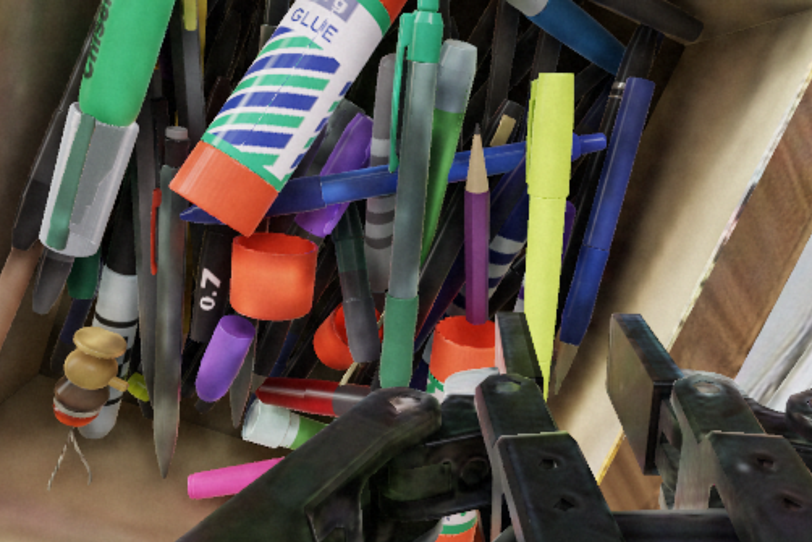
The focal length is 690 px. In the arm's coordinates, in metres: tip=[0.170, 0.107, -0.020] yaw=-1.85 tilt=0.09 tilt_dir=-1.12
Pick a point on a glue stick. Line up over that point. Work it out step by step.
Glue stick: pixel (291, 81)
Where the gripper would land: (528, 294)
Gap right in the picture ≈ -0.070 m
Gap up in the picture ≈ 0.065 m
Picture right, in the arm's axes = (cos(yaw), sin(yaw)) = (cos(-1.85), sin(-1.85)) = (-0.276, -0.961)
Picture up, in the arm's axes = (-sin(yaw), cos(yaw)) = (0.961, -0.276)
Move = gap right * picture right + gap up * picture up = -0.070 * (-0.276, -0.961) + 0.065 * (0.961, -0.276) = (0.082, 0.049) m
Goal = tip + move = (0.170, 0.107) + (0.082, 0.049) = (0.252, 0.156) m
Length of the move = sqrt(0.082^2 + 0.049^2) = 0.096 m
Lined up before moving (within 0.02 m)? 0.096 >= 0.02, so no
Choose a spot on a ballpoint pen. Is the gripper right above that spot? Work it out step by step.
Ballpoint pen: pixel (400, 330)
Where the gripper would land: (528, 294)
Gap right in the picture ≈ -0.040 m
Gap up in the picture ≈ -0.012 m
Picture right, in the arm's axes = (cos(yaw), sin(yaw)) = (cos(-1.85), sin(-1.85)) = (-0.276, -0.961)
Picture up, in the arm's axes = (-sin(yaw), cos(yaw)) = (0.961, -0.276)
Move = gap right * picture right + gap up * picture up = -0.040 * (-0.276, -0.961) + (-0.012) * (0.961, -0.276) = (0.000, 0.042) m
Goal = tip + move = (0.170, 0.107) + (0.000, 0.042) = (0.170, 0.149) m
Length of the move = sqrt(0.000^2 + 0.042^2) = 0.042 m
Lined up (within 0.02 m)? 0.042 >= 0.02, so no
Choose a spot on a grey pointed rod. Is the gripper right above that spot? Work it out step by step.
Grey pointed rod: pixel (170, 343)
Where the gripper would land: (528, 294)
Gap right in the picture ≈ -0.120 m
Gap up in the picture ≈ -0.021 m
Picture right, in the arm's axes = (cos(yaw), sin(yaw)) = (cos(-1.85), sin(-1.85)) = (-0.276, -0.961)
Picture up, in the arm's axes = (-sin(yaw), cos(yaw)) = (0.961, -0.276)
Move = gap right * picture right + gap up * picture up = -0.120 * (-0.276, -0.961) + (-0.021) * (0.961, -0.276) = (0.013, 0.121) m
Goal = tip + move = (0.170, 0.107) + (0.013, 0.121) = (0.183, 0.228) m
Length of the move = sqrt(0.013^2 + 0.121^2) = 0.122 m
Lined up (within 0.02 m)? 0.122 >= 0.02, so no
